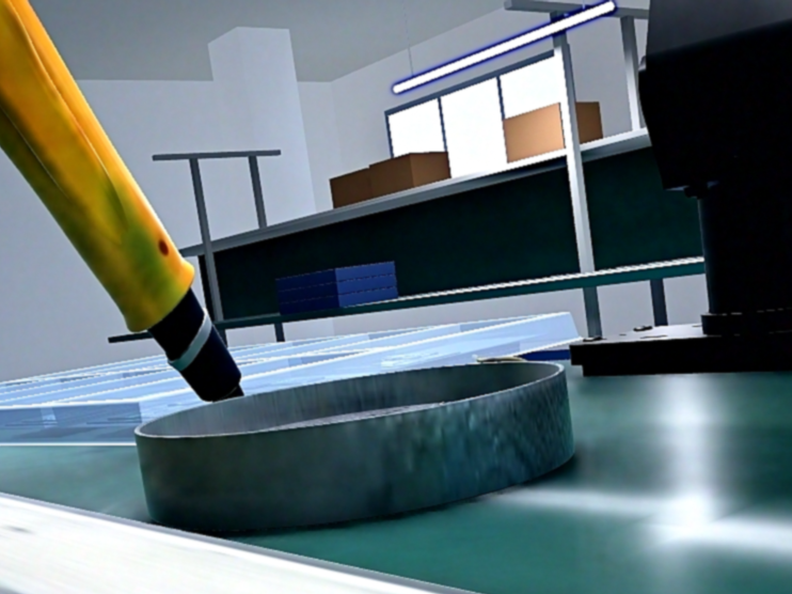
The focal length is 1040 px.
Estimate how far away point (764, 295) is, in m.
0.421
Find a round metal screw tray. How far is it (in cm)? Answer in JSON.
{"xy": [265, 446], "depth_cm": 25.4}
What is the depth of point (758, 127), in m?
0.403
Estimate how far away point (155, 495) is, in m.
0.284
